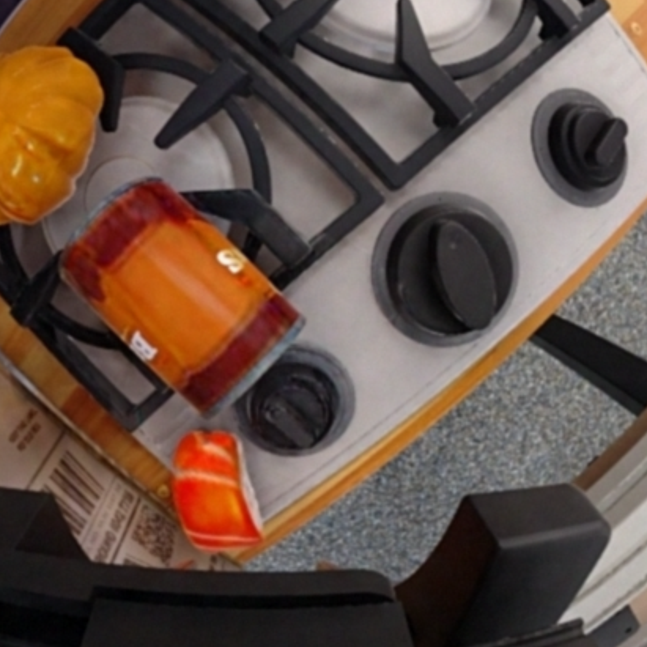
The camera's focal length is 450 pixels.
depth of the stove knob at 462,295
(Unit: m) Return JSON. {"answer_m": 0.148}
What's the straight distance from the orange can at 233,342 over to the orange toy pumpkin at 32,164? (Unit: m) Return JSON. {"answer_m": 0.080}
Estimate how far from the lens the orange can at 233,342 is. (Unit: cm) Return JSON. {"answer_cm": 11.2}
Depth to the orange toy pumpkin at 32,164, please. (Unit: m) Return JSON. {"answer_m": 0.105}
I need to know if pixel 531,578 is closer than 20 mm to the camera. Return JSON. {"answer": false}
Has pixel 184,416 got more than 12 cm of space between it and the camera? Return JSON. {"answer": true}
